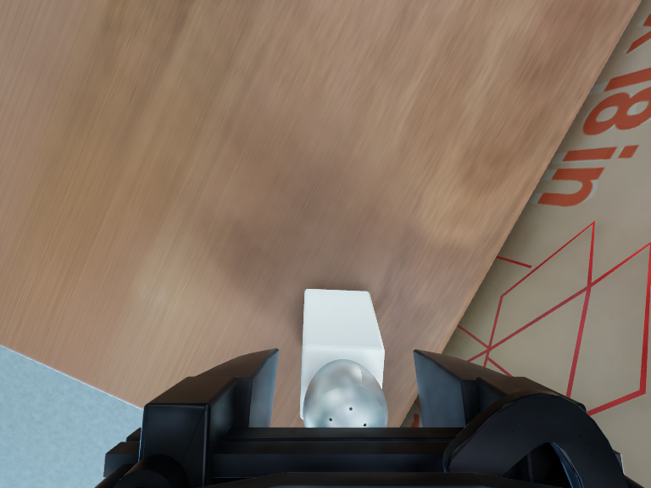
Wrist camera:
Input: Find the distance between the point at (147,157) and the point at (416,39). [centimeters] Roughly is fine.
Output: 15 centimeters.
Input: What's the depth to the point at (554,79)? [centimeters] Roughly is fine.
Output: 13 centimeters.
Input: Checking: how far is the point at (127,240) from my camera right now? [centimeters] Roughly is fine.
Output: 14 centimeters.
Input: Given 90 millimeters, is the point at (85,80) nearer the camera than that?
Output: No.
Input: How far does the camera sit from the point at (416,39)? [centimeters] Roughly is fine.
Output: 13 centimeters.
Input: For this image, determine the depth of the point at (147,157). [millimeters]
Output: 136 millimeters.
